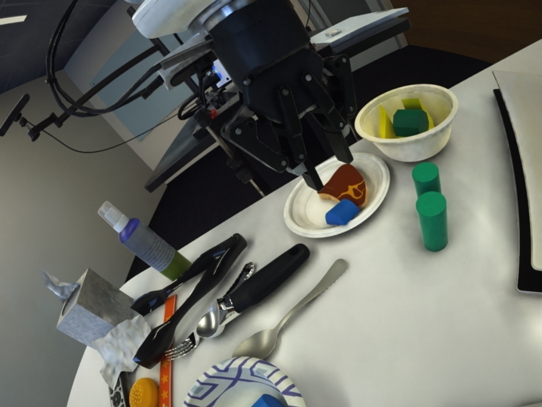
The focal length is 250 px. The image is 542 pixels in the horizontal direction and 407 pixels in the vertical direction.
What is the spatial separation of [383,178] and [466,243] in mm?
137

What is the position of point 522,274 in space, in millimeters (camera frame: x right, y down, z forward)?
(209, 59, 121)

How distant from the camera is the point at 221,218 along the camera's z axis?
209.3 cm

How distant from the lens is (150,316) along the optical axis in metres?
0.399

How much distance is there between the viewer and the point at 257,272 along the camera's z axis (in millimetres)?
296

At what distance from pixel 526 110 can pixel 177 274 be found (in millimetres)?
575

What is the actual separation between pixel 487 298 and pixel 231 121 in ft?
0.870

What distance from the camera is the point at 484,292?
14.6cm

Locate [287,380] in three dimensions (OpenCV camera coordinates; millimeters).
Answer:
(13, 145, 166)

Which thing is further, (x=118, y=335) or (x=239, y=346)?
(x=118, y=335)

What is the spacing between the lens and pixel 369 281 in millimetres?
228

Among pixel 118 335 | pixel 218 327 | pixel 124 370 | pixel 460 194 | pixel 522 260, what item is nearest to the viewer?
pixel 522 260

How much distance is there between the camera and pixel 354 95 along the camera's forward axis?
21.0 cm

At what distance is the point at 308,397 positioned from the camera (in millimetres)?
176

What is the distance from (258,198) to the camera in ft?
6.466

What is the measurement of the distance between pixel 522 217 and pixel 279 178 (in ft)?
6.106

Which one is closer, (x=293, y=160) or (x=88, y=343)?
(x=293, y=160)
